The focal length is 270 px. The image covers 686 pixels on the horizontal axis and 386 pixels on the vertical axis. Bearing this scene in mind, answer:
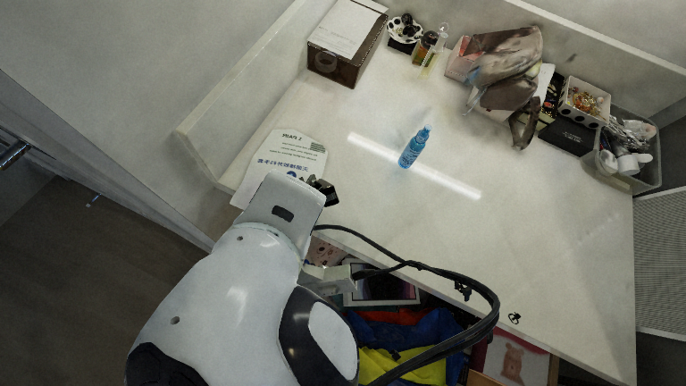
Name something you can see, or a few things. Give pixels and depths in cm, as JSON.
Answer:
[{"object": "grey brown bag", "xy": [503, 61], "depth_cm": 55.3}, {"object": "clear container", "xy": [608, 179], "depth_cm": 63.1}, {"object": "patterned tray", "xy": [567, 112], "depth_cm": 65.0}, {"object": "white paper", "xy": [330, 35], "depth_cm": 61.2}]

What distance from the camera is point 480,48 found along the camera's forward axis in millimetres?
629

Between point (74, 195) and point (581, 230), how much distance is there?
2006 mm

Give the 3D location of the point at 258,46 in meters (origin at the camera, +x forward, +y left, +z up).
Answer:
(0.464, 0.143, 0.248)

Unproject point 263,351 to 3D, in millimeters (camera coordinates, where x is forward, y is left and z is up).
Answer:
(186, 53, -107)

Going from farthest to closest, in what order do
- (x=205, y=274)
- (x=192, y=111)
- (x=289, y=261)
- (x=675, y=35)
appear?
(x=675, y=35), (x=192, y=111), (x=289, y=261), (x=205, y=274)

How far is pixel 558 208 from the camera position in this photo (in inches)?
23.59

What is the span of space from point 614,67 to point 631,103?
11.9cm

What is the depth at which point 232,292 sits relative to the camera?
0.623ft

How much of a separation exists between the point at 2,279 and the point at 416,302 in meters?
1.744

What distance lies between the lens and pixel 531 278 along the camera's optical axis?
0.527m

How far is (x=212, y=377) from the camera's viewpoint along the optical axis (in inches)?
6.02

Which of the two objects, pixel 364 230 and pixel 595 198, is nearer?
pixel 364 230

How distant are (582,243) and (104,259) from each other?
1765 mm

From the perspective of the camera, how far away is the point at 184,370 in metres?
0.151

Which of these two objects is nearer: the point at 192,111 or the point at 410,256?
the point at 192,111

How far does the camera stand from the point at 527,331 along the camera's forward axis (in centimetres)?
48.7

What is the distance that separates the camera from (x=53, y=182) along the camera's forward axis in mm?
1380
